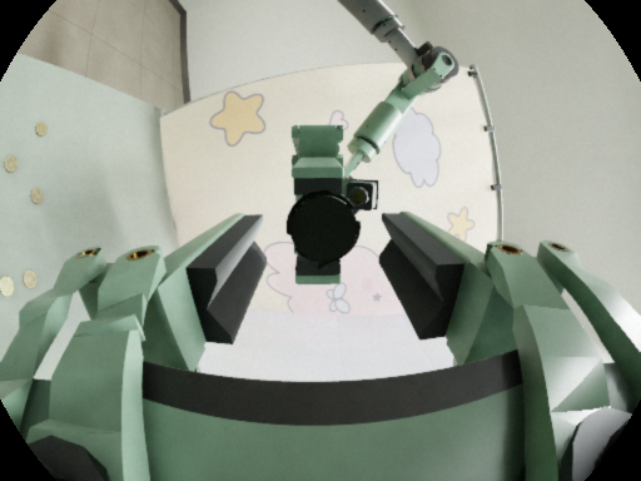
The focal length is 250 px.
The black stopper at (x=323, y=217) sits 109 mm from the camera.
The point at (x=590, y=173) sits 806 mm from the camera.
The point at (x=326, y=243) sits 113 mm from the camera.
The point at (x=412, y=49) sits 351 mm from the camera.
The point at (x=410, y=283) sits 70 mm from the camera.
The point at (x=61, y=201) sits 205 mm from the camera.
